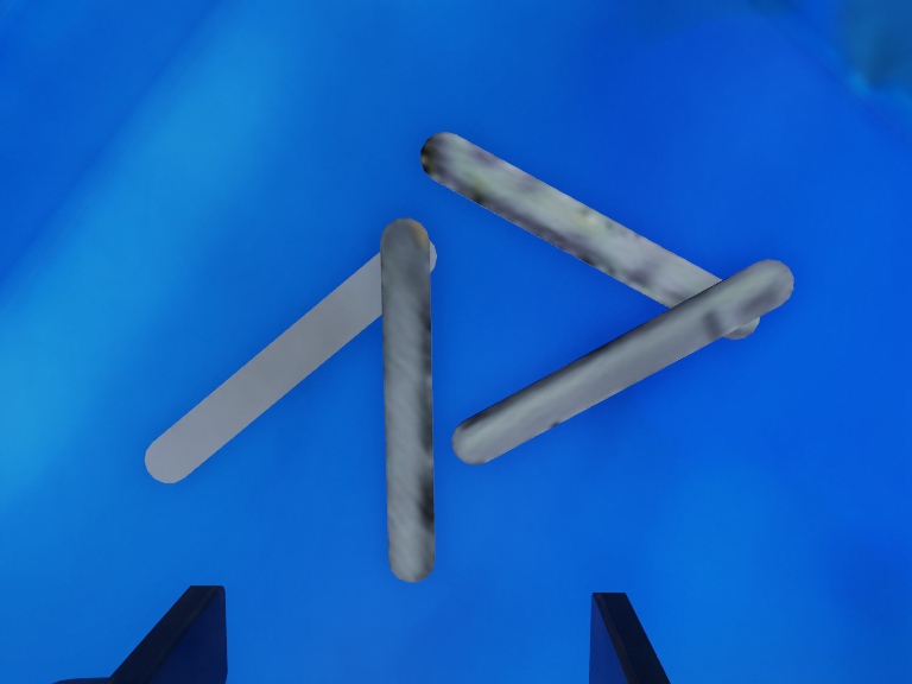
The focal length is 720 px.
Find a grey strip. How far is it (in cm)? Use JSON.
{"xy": [417, 461], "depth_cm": 19.6}
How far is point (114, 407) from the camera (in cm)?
20.0
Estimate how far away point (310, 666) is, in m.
0.207
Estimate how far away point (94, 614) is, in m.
0.207
